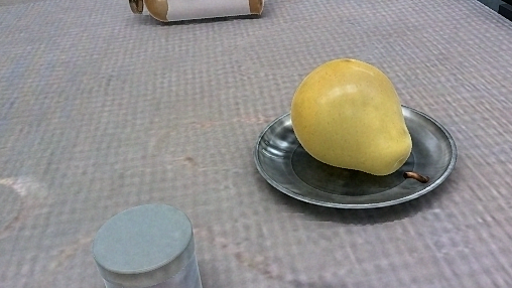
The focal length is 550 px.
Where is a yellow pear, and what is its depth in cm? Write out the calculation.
Position in the image: (336, 117)
Edge pixels: (330, 61), (363, 172)
Size in the image = √((363 - 330)² + (172 - 61)²) = 116 px
Physical size ≈ 7.6 cm
Distance = focal length · physical size / size in the image = 550 · 7.6 / 116 = 36.0 cm
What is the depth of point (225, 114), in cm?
47.4
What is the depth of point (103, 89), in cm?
54.5
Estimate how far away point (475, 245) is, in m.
0.311
